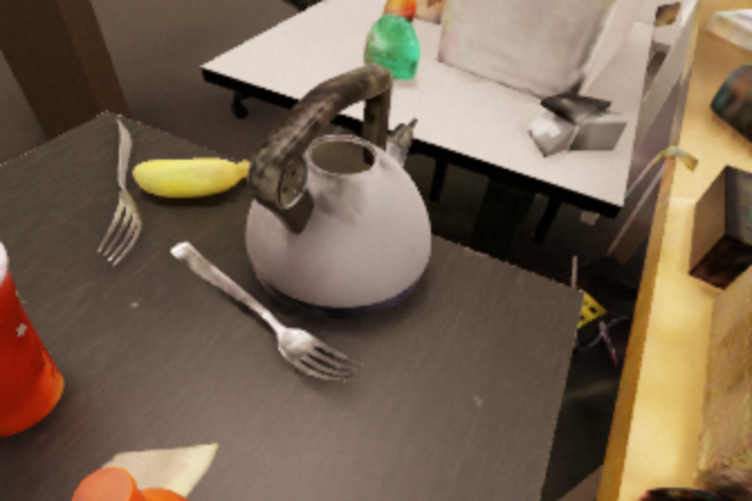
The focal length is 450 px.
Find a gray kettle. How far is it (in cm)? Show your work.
Position in the image: (364, 207)
Edges: (319, 83), (349, 318)
Size in the image = sqrt((349 - 319)^2 + (318 - 83)^2) = 237 px
Physical size ≈ 14.7 cm
Distance from the camera = focal length * physical size / size in the image = 450 * 14.7 / 237 = 27.9 cm
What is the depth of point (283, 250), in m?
0.292
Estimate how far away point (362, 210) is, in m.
0.284
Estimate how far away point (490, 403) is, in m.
0.296
